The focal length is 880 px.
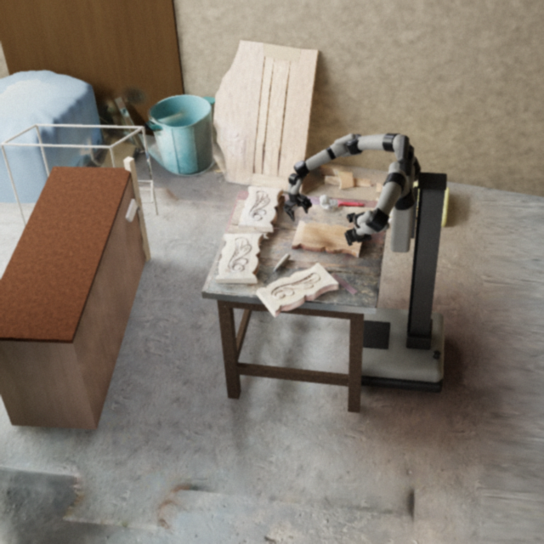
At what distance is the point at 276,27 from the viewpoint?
5690 mm

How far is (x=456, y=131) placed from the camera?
5741mm

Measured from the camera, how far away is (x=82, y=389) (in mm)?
4321

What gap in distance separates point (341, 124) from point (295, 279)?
2219 mm

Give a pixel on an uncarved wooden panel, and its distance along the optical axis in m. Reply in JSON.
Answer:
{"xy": [313, 240], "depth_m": 4.296}

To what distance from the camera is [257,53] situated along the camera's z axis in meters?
5.797

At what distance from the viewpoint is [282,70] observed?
5.783 metres

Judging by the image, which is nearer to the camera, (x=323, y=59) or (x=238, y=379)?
(x=238, y=379)

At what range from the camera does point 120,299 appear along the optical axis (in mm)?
4927

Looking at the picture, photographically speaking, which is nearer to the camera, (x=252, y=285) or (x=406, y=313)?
(x=252, y=285)

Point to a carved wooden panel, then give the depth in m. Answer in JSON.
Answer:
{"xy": [263, 206], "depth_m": 4.461}

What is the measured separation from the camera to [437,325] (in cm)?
472.2

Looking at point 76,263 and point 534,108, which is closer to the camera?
point 76,263

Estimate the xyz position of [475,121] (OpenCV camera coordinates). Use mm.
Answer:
(1308, -964, 5649)

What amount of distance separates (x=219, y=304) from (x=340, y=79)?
2243mm

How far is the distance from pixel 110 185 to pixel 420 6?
2.139 m

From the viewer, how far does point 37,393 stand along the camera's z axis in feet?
14.353

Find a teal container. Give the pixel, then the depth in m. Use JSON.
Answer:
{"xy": [185, 151], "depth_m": 6.023}

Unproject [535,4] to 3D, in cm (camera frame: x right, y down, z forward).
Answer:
(151.2, -153.2, 503.7)

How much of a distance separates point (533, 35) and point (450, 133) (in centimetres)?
85.1
